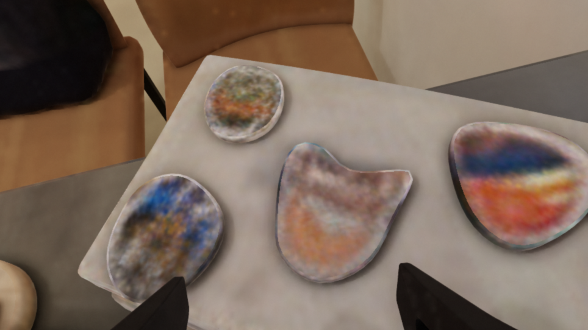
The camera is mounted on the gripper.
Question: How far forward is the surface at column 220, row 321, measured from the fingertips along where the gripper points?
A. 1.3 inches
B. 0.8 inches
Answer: A

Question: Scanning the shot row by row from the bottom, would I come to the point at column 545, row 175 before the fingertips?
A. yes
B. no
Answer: B

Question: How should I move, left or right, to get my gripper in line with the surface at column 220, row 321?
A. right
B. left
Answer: B

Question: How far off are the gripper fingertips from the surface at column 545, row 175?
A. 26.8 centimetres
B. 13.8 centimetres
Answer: B

